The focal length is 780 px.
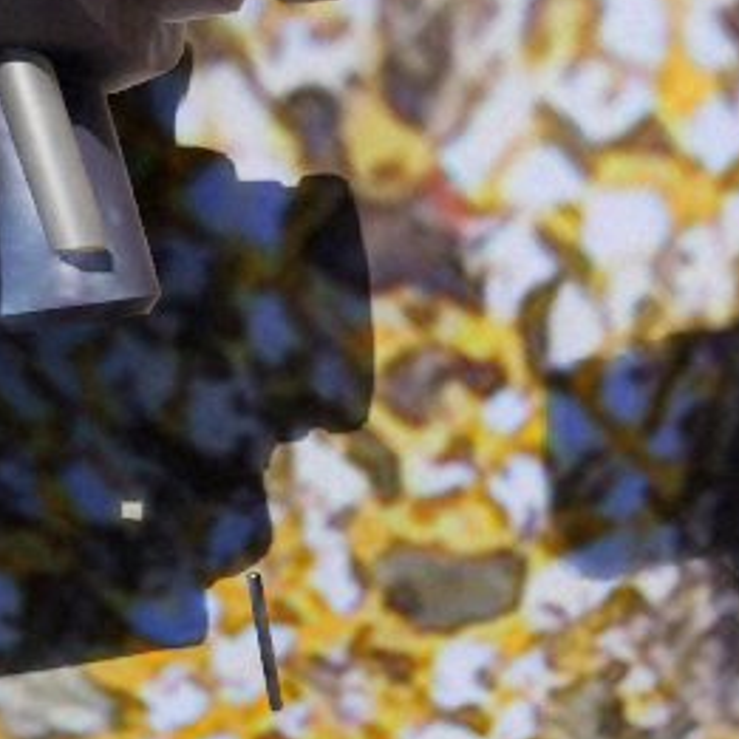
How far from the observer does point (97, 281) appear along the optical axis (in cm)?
6.8

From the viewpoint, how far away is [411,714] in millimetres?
129

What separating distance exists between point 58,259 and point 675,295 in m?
0.08

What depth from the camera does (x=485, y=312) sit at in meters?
0.12

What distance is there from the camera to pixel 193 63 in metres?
0.12

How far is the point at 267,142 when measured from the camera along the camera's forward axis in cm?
12.0

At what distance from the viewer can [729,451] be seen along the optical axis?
0.377 feet

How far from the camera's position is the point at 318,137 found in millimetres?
119

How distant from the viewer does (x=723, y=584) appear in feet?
0.39

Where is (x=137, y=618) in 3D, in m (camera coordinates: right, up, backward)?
(-0.036, -0.042, -0.133)

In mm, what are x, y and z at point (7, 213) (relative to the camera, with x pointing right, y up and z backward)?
(-23, 9, -66)

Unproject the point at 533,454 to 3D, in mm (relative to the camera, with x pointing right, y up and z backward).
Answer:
(26, -14, -120)

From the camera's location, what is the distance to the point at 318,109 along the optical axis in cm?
11.8
